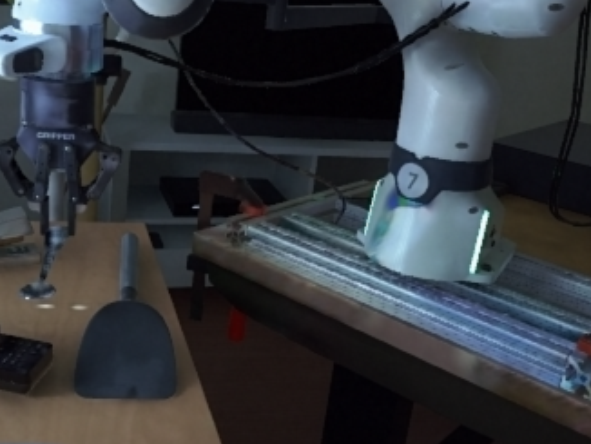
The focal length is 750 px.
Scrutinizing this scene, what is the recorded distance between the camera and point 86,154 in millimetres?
770

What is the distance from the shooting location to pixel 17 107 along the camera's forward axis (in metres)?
2.430

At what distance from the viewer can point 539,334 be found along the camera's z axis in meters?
0.820

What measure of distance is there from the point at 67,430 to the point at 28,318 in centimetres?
19.4

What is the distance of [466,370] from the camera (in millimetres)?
845

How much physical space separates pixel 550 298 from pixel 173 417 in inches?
22.64

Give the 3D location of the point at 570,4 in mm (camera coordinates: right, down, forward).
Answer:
(267, -213, 755)

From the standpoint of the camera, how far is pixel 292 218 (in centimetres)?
107.0

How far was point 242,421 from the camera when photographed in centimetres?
189.5

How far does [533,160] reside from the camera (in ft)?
4.696

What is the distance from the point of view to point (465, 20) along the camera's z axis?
820mm

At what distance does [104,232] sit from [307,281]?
0.277 meters

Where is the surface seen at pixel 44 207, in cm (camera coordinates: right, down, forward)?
(-26.8, -1.5, 78.3)
